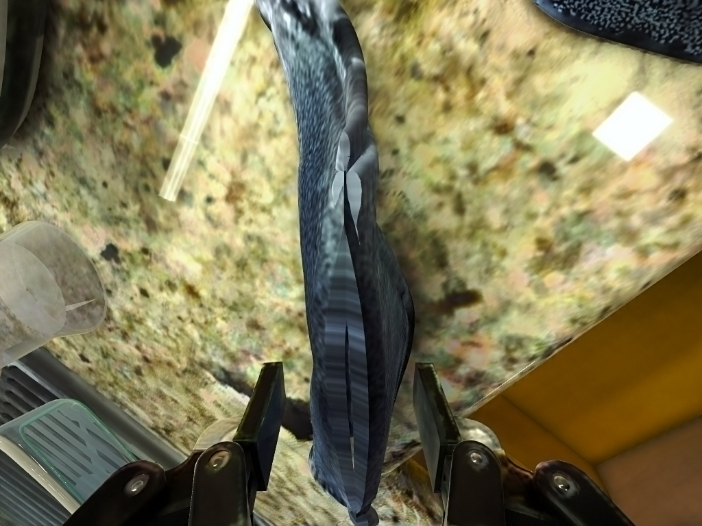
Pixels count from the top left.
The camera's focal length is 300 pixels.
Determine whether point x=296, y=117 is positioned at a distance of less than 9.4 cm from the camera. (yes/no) no
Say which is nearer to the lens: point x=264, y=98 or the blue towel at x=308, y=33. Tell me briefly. The blue towel at x=308, y=33 is the nearer one.
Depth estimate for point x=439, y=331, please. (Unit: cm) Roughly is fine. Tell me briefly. Maybe 16 cm.
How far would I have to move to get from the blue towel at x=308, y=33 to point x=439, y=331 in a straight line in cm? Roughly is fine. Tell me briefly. About 14 cm apart.
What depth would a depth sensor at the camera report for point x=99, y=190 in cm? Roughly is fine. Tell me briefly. Somewhere near 19 cm.
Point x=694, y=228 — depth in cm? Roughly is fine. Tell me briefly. 12 cm from the camera.
